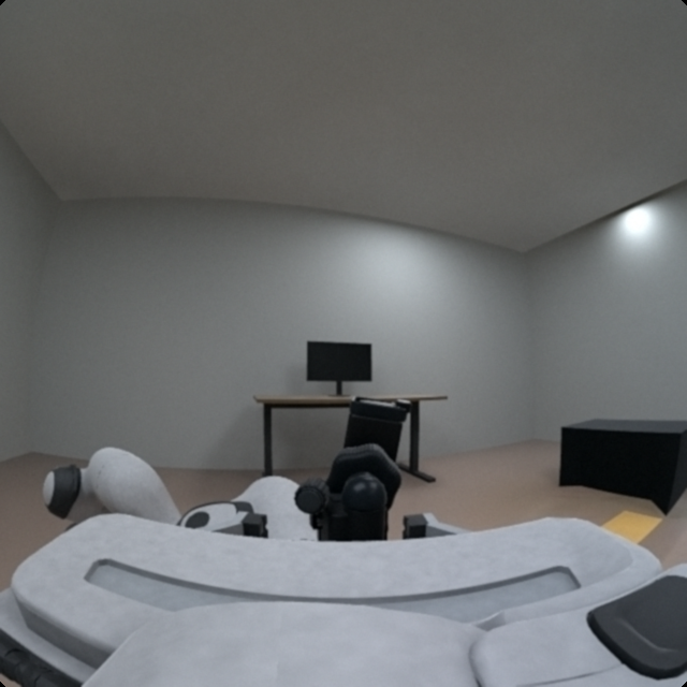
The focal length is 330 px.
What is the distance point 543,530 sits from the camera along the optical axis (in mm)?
94

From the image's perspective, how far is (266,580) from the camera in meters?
0.077

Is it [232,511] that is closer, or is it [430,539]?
[430,539]

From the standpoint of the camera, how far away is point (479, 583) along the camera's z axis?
7.1cm

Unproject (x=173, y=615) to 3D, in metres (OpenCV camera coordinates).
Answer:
(-0.027, 0.043, 0.035)

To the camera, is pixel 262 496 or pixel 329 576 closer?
pixel 329 576

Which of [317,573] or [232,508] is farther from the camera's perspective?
[232,508]

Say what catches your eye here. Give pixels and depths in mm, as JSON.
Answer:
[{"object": "black stand", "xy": [359, 467], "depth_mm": 179}]

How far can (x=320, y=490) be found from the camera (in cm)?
15.0

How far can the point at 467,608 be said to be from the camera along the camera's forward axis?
0.207 ft

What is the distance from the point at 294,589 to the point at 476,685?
66 mm

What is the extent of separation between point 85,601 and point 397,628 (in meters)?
0.077

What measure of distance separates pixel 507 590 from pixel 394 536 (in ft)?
5.895

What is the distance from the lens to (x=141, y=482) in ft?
1.342

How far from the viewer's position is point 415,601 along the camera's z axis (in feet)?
0.228

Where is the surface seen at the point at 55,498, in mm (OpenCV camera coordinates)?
(-507, 273, 382)

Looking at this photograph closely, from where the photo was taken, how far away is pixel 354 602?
7.0 centimetres

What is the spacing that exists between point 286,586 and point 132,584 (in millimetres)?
46
